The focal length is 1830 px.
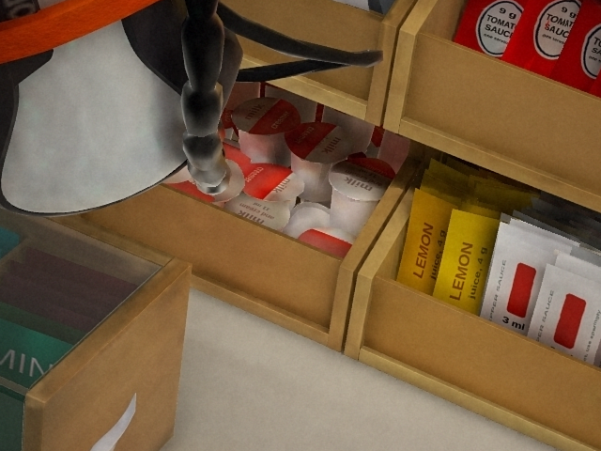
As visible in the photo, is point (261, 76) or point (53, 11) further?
point (261, 76)

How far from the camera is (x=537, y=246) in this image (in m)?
0.829

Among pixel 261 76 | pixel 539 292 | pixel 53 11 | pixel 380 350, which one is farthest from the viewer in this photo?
pixel 380 350

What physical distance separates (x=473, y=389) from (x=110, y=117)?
15.53 inches

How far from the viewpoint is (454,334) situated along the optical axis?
854mm

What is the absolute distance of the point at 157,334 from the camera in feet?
2.519

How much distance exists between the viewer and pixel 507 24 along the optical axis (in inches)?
32.07

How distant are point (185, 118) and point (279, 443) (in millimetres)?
359

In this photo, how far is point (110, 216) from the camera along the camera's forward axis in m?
0.931

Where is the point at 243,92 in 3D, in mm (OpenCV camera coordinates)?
(-31, -72, 988)

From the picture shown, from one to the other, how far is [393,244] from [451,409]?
0.271ft

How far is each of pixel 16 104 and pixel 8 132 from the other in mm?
12

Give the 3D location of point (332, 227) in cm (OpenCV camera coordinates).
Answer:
(1.6, 0.1, 91.4)

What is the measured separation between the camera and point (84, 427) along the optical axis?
734mm

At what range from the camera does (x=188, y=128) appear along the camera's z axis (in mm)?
503

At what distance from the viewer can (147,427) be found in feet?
2.614
